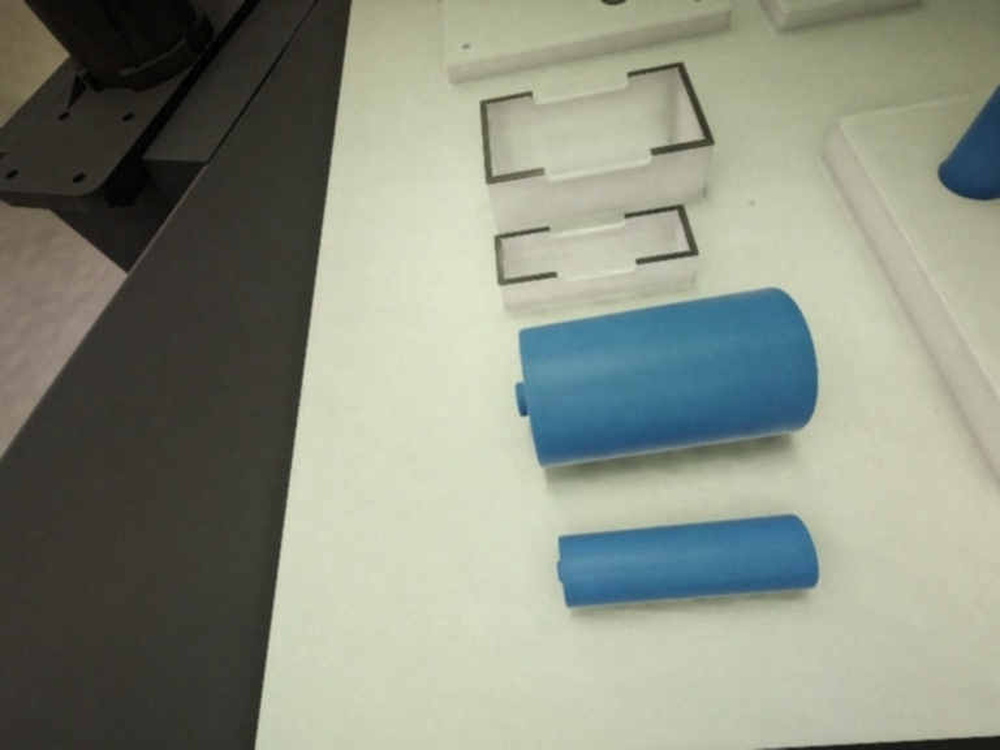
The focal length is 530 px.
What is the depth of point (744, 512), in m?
0.121
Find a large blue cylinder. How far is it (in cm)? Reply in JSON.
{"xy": [710, 392], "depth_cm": 10.5}
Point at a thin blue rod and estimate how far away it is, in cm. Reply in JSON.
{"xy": [776, 548], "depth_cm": 10.3}
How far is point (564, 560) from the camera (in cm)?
10.8
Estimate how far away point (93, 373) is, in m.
0.185
